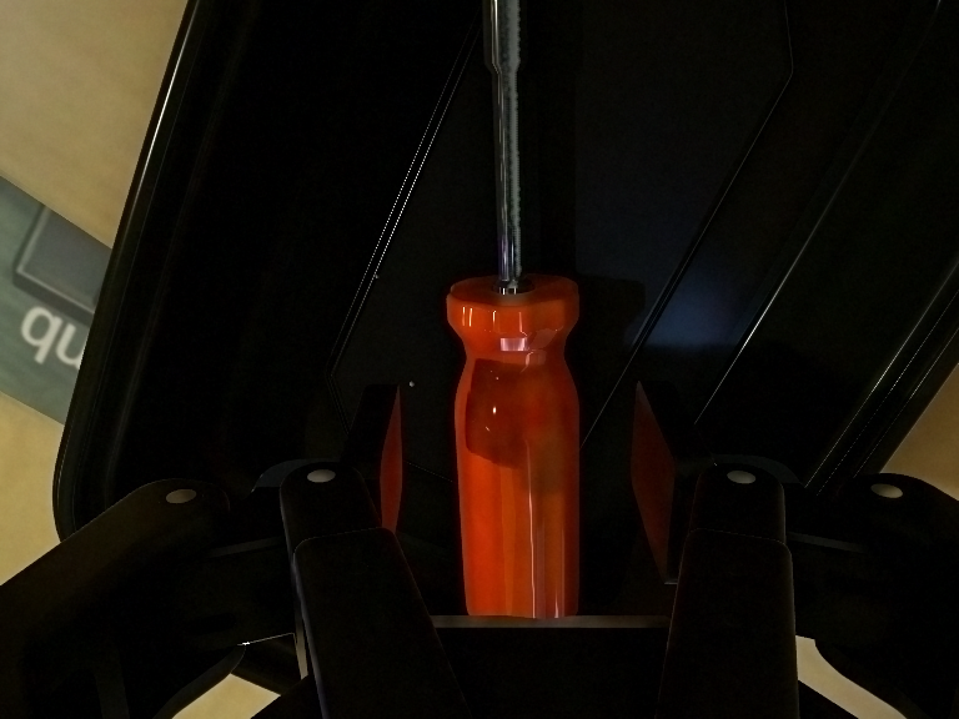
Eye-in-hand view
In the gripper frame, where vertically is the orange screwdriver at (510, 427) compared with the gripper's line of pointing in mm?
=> 5mm down
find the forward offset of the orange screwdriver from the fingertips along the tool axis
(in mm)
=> about 10mm
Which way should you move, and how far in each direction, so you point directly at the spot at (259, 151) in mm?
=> 52mm to the left / 51mm up
